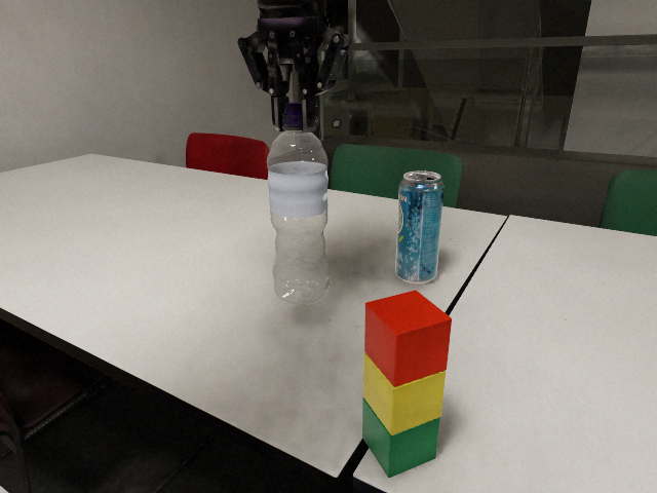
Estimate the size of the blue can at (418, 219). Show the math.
Real size ≈ 17.1 cm
Endpoints: (413, 283), (423, 171)
Size in the image = √((423 - 413)² + (283 - 171)²) = 112 px
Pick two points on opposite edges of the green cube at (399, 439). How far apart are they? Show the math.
Real size ≈ 6.9 cm
Endpoints: (362, 436), (437, 444)
Size in the image = √((437 - 362)² + (444 - 436)²) = 75 px
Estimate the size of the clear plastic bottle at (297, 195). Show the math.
Real size ≈ 21.2 cm
Endpoints: (297, 130), (299, 303)
Size in the image = √((299 - 297)² + (303 - 130)²) = 173 px
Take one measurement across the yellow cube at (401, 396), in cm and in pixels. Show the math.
Real size ≈ 6.8 cm
Endpoints: (363, 392), (442, 401)
Size in the image = √((442 - 363)² + (401 - 392)²) = 80 px
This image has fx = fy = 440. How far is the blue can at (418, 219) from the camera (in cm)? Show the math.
Depth = focal length × real size / size in the image = 440 × 17.1 / 112 = 67.2 cm
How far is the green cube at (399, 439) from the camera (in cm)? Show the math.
Depth = focal length × real size / size in the image = 440 × 6.9 / 75 = 40.5 cm
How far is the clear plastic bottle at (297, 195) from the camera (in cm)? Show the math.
Depth = focal length × real size / size in the image = 440 × 21.2 / 173 = 53.9 cm
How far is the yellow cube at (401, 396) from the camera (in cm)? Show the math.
Depth = focal length × real size / size in the image = 440 × 6.8 / 80 = 37.4 cm
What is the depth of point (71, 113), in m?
1.675
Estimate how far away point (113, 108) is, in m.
1.815
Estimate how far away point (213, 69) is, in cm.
223.1
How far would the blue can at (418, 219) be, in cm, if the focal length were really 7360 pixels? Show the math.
Depth = focal length × real size / size in the image = 7360 × 17.1 / 112 = 1123.7 cm
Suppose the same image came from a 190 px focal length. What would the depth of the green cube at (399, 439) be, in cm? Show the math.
Depth = focal length × real size / size in the image = 190 × 6.9 / 75 = 17.5 cm
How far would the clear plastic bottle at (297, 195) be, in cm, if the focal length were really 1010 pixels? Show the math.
Depth = focal length × real size / size in the image = 1010 × 21.2 / 173 = 123.8 cm
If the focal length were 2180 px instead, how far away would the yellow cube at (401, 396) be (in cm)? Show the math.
Depth = focal length × real size / size in the image = 2180 × 6.8 / 80 = 185.3 cm
